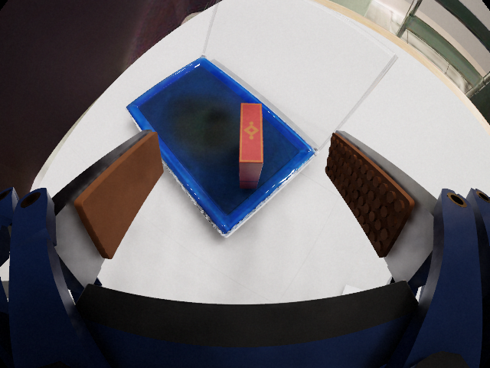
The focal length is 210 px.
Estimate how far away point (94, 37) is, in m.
0.594
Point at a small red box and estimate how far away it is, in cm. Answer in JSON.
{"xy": [246, 152], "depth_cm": 8.8}
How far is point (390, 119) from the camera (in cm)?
16.9
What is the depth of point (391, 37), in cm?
25.4
